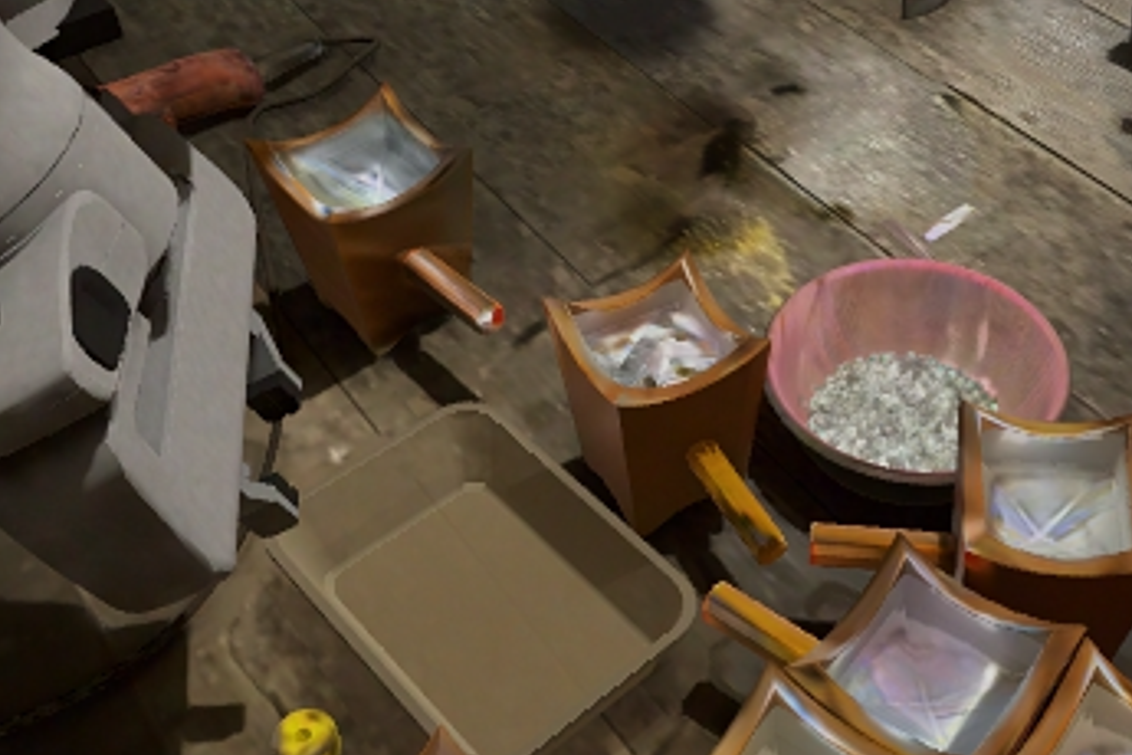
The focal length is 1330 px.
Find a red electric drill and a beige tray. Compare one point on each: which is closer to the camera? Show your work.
Red electric drill: pixel (218, 83), depth: about 97.5 cm
Beige tray: pixel (490, 638), depth: about 68.1 cm
Depths: 68.1 < 97.5
Closer: beige tray
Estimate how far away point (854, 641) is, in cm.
56.2
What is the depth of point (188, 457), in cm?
43.9
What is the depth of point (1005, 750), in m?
0.523
